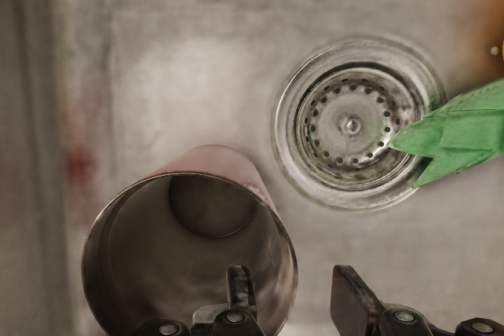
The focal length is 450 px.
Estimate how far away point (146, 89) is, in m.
0.303
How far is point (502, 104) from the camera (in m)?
0.248
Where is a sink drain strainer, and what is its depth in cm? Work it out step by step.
Position in the image: (348, 155)
Edge pixels: (340, 185), (370, 66)
Span in the image = √((370 − 340)² + (185 − 66)²) = 123 px
Physical span ≈ 8.3 cm
Depth = focal length × physical span ÷ span in the image = 450 × 8.3 ÷ 123 = 30.4 cm
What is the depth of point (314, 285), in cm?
32.7
